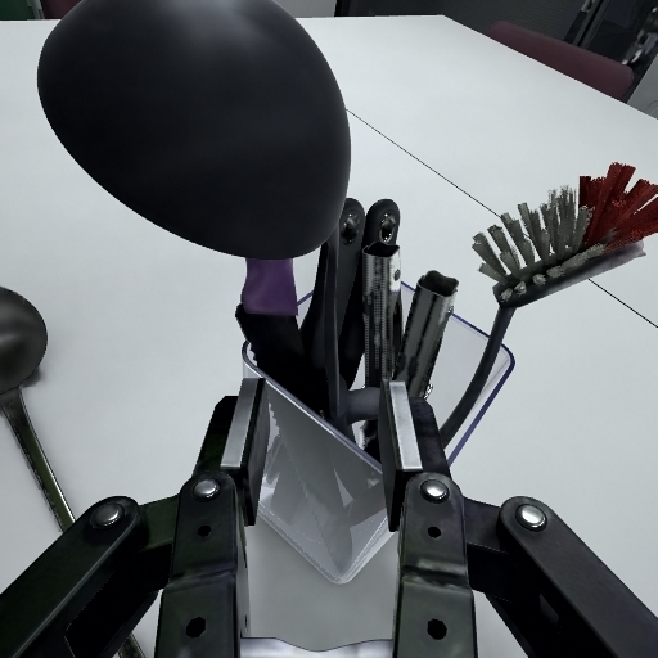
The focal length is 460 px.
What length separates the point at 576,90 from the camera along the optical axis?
3.693 ft

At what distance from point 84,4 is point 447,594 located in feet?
0.465

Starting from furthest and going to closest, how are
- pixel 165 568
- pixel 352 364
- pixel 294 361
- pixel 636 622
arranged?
1. pixel 352 364
2. pixel 294 361
3. pixel 165 568
4. pixel 636 622

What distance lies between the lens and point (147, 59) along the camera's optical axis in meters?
0.096

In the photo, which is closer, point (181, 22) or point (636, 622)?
point (636, 622)

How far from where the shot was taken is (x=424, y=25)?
1.287 m

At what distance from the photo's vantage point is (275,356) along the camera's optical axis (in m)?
0.225

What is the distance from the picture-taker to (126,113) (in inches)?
3.79

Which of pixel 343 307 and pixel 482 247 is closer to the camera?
pixel 482 247

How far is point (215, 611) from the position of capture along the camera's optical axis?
72mm

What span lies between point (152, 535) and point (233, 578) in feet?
0.090

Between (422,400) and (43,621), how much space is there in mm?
97

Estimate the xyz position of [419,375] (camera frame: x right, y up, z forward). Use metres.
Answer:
(0.046, -0.024, 0.236)

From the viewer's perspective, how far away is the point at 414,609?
7.2cm

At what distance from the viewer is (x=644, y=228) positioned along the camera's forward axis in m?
0.174

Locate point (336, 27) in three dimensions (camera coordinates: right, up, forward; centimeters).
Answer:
(1.7, 73.2, 112.5)
